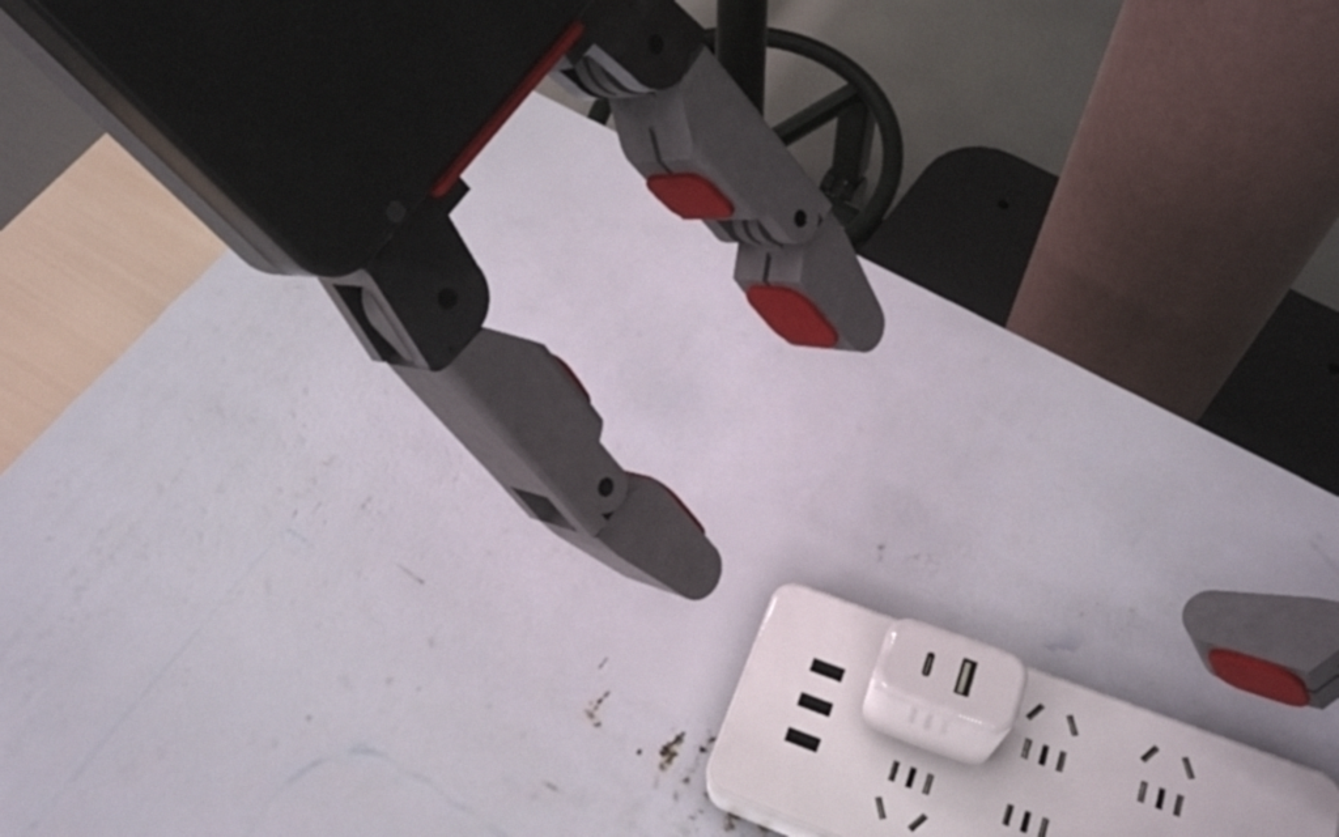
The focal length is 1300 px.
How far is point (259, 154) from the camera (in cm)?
31.1
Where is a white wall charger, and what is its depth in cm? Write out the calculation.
Location: (942, 713)
Opposite edges: (874, 669), (1017, 716)
Size in the image = √((1017 − 874)² + (716 − 669)²) = 151 px
Actual size ≈ 4.8 cm
Depth = focal length × actual size ÷ size in the image = 1300 × 4.8 ÷ 151 = 41.3 cm
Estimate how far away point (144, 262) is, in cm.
64.0
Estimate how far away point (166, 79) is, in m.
0.296
